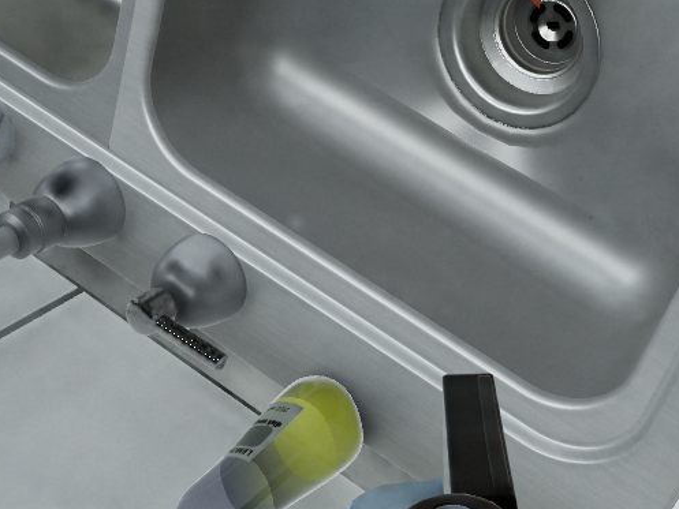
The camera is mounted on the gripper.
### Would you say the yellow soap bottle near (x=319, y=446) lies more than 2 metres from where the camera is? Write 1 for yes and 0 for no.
0

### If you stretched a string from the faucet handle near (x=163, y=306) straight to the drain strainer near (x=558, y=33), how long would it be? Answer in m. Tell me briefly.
My estimate is 0.310 metres.

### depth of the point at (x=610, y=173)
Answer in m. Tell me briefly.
0.749 metres or so.

